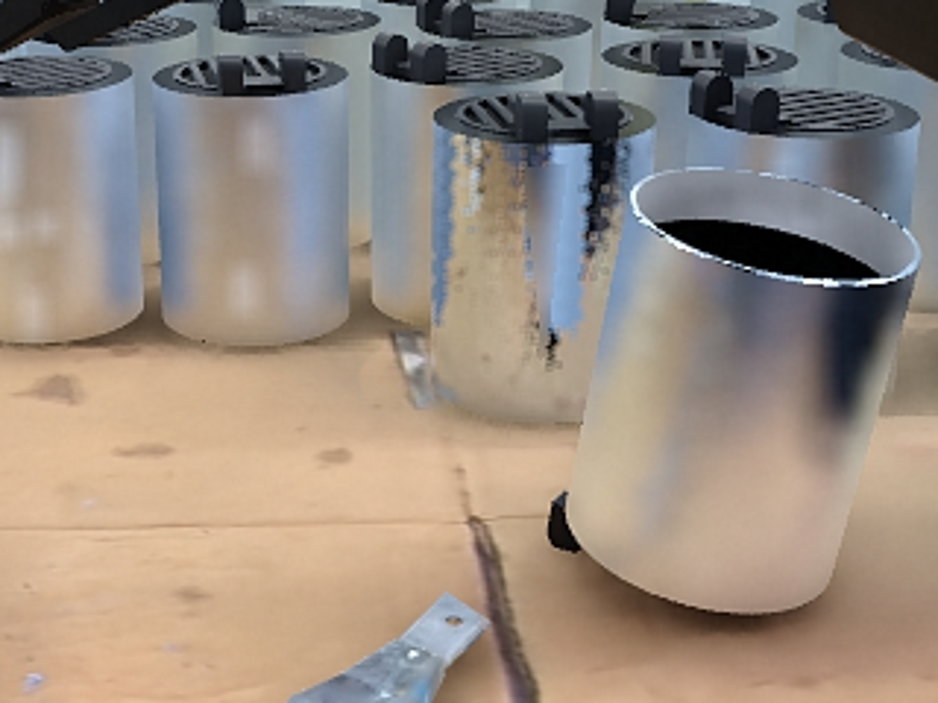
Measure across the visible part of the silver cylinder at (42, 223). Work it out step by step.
Physical span: about 12.6 cm
Edge pixels: (34, 56), (48, 342)
Span in the image = sqrt((48 - 34)^2 + (342 - 56)^2) = 286 px
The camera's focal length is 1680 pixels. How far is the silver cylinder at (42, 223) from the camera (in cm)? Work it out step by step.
Depth = focal length * physical span / span in the image = 1680 * 12.6 / 286 = 74.0 cm
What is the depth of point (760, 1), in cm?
90.1
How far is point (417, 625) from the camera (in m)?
0.487
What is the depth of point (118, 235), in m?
0.725
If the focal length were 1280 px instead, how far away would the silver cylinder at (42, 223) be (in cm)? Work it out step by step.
Depth = focal length * physical span / span in the image = 1280 * 12.6 / 286 = 56.4 cm
